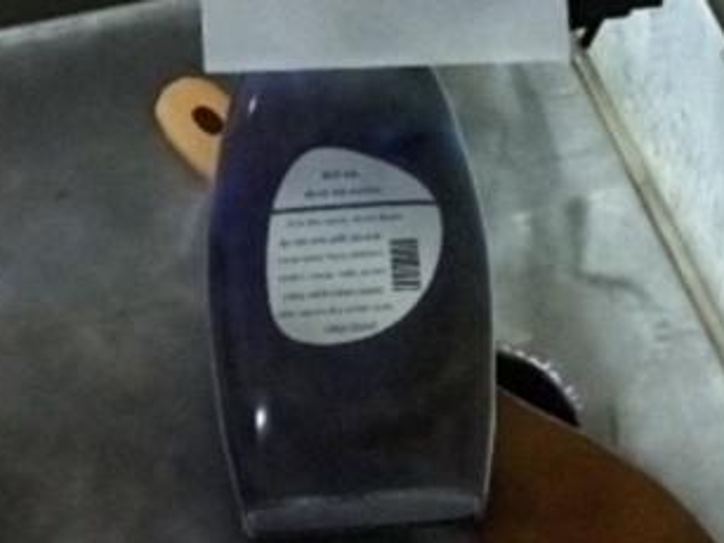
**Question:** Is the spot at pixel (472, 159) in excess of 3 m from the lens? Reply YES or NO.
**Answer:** NO

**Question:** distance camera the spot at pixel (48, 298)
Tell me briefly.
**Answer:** Roughly 1.27 m from the viewpoint.

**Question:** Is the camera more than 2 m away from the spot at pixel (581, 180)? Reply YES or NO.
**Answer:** NO

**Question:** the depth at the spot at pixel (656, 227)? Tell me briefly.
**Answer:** Roughly 1.30 m from the viewpoint.

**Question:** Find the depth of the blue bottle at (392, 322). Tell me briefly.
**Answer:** 1.18 m, roughly.

